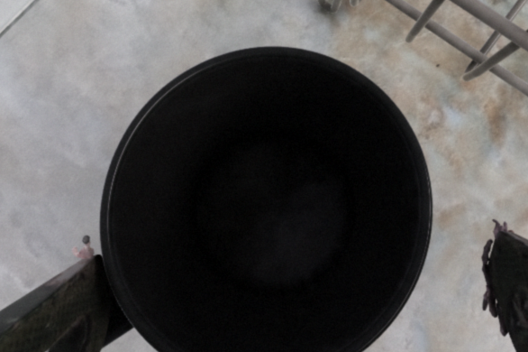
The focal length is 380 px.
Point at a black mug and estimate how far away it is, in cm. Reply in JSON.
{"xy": [324, 175], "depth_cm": 17.9}
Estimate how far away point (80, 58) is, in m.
0.200
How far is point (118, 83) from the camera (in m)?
0.198
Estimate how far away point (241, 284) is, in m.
0.167
